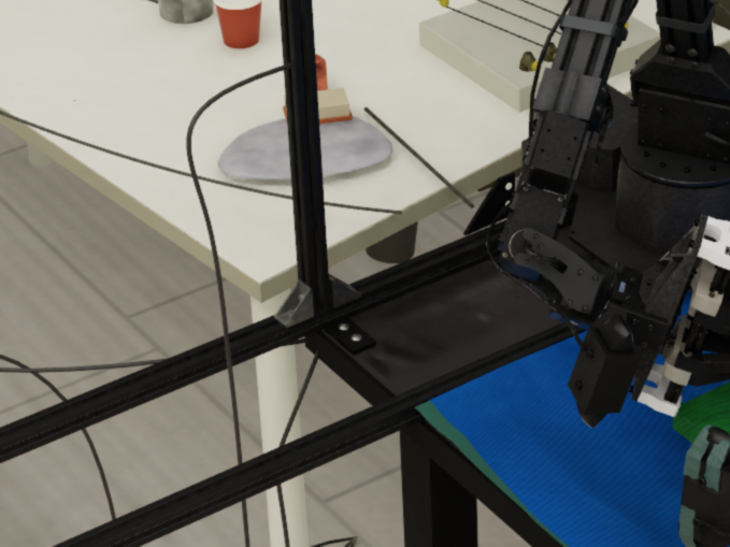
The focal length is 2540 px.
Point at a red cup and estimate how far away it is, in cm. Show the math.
Position in the image: (242, 28)
Edge pixels: (217, 15), (261, 15)
Span in pixels = 261 - 217 = 44 px
True span: about 4.6 cm
Distance from the camera = focal length * true span / span in pixels = 2540 * 4.6 / 44 = 265.5 cm
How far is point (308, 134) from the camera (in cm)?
209.5
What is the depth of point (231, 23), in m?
2.640
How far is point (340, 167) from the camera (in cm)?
243.2
